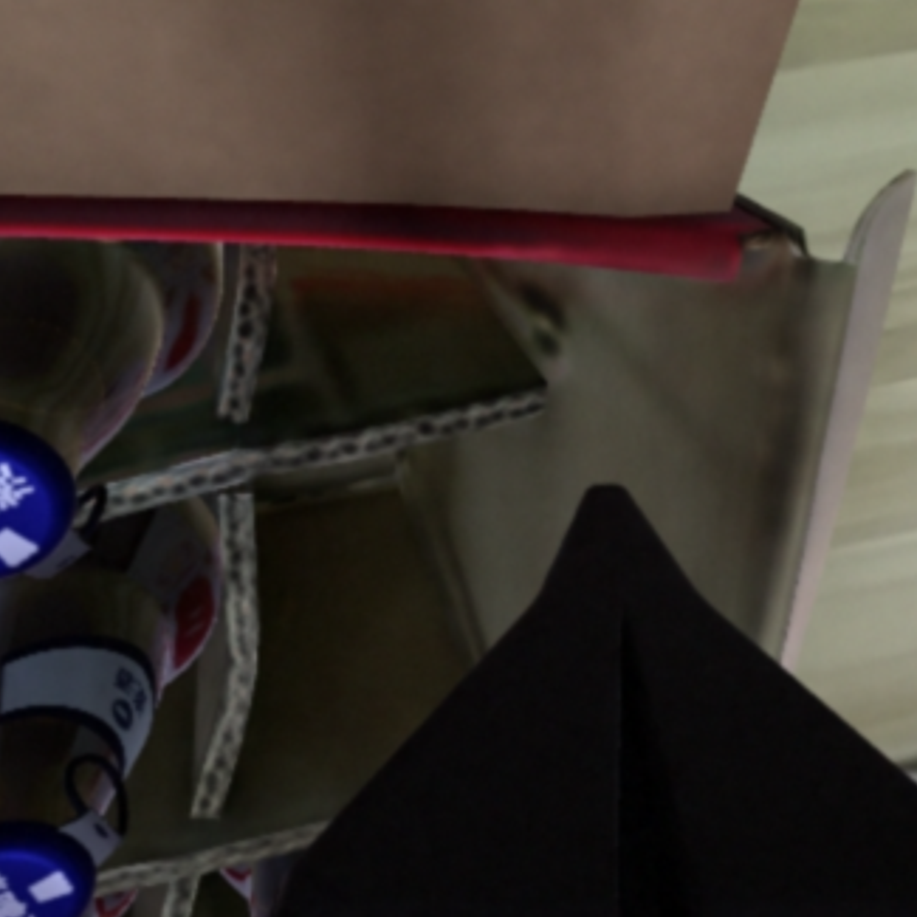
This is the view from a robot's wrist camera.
Relative to my fingers, point (x=179, y=119) is on my left.
The left/right gap between the gripper fingers and point (x=416, y=18) measures 2 centimeters to the left.
From the viewpoint of this photo, point (x=416, y=18) is 11 centimeters away.
Point (x=179, y=119) has a depth from the camera of 11 centimeters.
